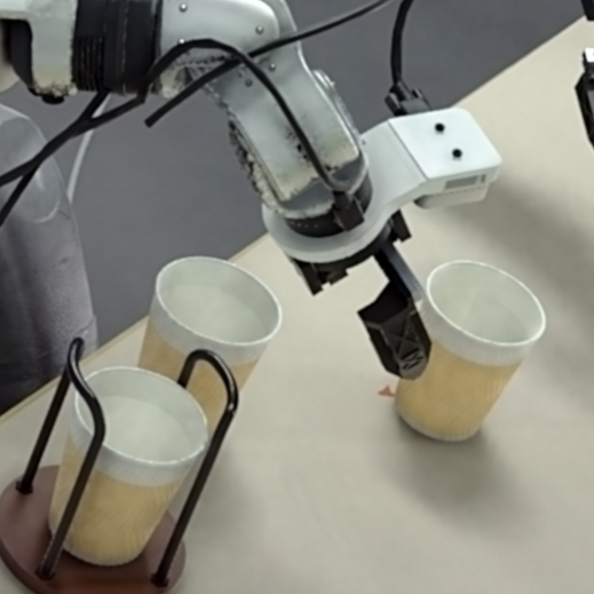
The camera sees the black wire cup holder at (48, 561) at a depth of 1.7m.
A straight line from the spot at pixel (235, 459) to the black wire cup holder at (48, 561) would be 0.2m long.
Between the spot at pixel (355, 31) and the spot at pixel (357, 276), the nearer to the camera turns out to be the spot at pixel (357, 276).
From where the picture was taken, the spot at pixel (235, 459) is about 1.9m away.
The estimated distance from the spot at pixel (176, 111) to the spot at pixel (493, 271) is 1.6m.
